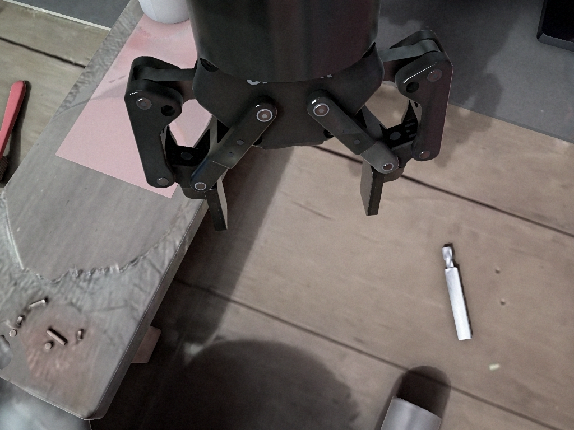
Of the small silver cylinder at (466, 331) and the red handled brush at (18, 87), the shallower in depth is the small silver cylinder.
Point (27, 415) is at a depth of 0.320m.
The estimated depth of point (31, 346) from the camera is 0.332m.
